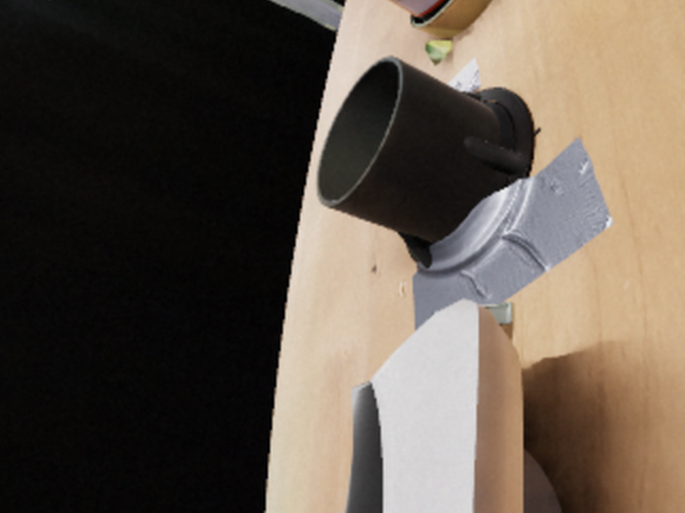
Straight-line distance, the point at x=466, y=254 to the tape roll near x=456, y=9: 168 millimeters.
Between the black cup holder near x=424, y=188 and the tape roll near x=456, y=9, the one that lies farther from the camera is the tape roll.
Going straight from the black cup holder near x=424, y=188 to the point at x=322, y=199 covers 54 millimeters.
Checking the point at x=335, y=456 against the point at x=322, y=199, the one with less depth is the point at x=322, y=199.
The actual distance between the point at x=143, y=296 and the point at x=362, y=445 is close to 497 millimeters.
